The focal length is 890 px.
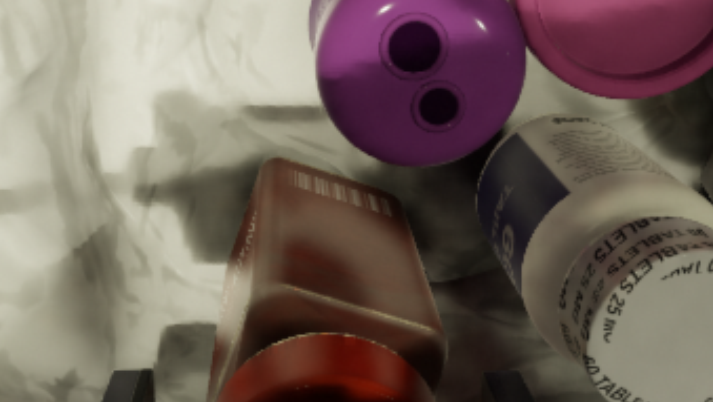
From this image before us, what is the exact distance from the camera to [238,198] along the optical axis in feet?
0.833

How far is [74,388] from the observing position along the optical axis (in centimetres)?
22.2

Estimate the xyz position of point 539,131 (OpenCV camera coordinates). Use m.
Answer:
(0.047, -0.018, 0.232)

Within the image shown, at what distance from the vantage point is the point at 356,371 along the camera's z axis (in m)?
0.154

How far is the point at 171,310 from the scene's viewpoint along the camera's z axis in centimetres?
25.6

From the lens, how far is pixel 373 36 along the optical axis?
17.8cm

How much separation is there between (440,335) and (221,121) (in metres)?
0.096

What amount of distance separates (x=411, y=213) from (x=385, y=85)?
0.076m

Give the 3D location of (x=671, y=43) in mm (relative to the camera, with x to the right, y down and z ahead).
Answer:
(66, -33, 192)

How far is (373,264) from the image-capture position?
0.201 metres

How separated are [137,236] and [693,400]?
14.8 centimetres

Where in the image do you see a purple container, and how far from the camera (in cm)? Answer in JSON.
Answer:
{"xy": [402, 62], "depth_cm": 17.9}

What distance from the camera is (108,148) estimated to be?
24.3cm

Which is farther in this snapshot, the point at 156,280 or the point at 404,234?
the point at 156,280

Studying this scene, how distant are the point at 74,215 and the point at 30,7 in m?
0.054

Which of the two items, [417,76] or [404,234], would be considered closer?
[417,76]

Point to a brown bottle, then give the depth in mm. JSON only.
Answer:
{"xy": [293, 270], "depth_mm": 183}

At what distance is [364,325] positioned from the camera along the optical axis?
174 millimetres
